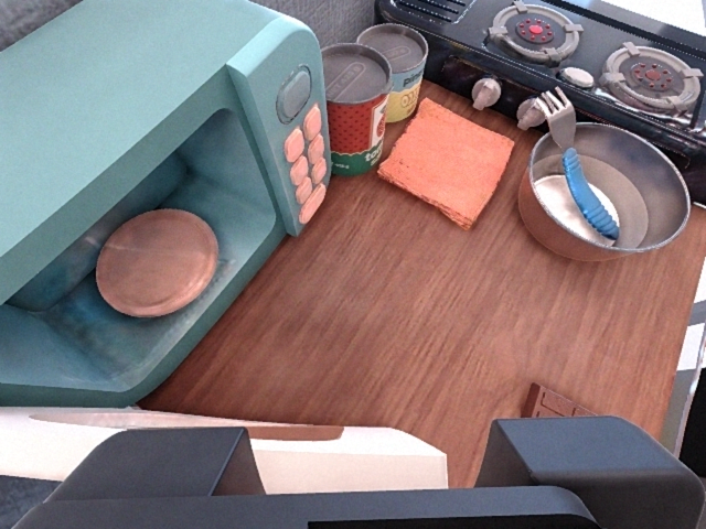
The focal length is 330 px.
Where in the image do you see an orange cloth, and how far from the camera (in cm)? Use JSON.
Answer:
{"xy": [442, 164], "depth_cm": 30.4}

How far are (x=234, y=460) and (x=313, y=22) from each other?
37.7cm

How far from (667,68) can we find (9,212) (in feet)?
1.570

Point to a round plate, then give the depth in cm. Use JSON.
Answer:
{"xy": [166, 269], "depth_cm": 23.2}

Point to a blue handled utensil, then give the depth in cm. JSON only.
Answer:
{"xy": [566, 115], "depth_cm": 26.7}

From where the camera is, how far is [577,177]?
0.276 m

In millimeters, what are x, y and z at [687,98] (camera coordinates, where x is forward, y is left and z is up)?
(287, -289, 143)

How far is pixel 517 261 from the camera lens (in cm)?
27.7

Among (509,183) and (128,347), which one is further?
(509,183)

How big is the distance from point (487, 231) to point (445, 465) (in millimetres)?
237

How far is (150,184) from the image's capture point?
0.248 m

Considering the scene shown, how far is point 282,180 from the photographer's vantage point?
214 mm

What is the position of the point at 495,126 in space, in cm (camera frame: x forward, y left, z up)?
(33.7, -14.5, 14.0)

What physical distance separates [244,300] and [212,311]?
2.8cm

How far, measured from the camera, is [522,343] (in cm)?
25.1

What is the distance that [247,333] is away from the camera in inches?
9.89

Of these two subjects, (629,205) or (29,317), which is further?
(629,205)

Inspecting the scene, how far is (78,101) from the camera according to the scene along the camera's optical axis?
0.135 m

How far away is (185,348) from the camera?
0.235 m
